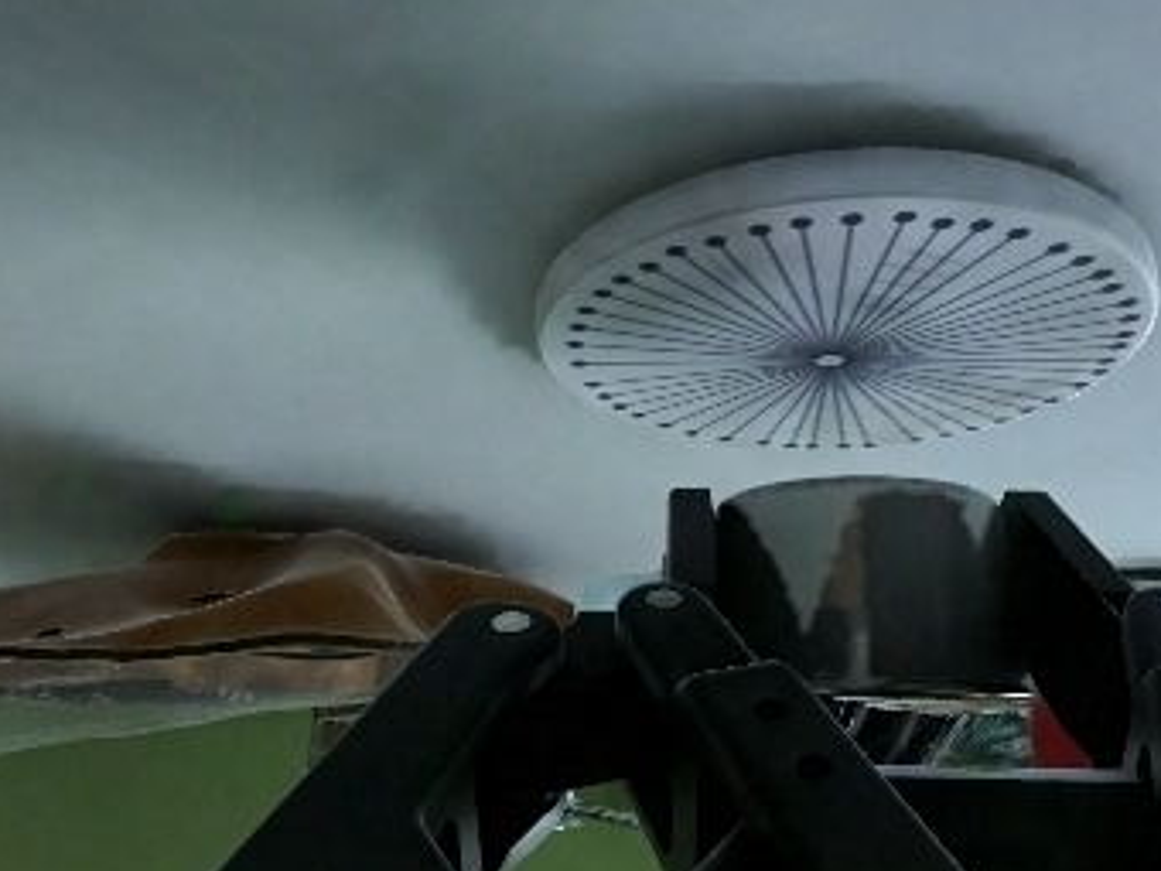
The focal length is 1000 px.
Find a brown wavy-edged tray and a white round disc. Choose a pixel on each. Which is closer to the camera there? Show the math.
Brown wavy-edged tray: at (151, 606), depth ≈ 29.5 cm
White round disc: at (923, 285), depth ≈ 14.9 cm
Compare the depths: 14.9 < 29.5
Closer: white round disc
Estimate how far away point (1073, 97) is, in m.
0.121
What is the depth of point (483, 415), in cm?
23.2
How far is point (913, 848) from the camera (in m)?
0.077
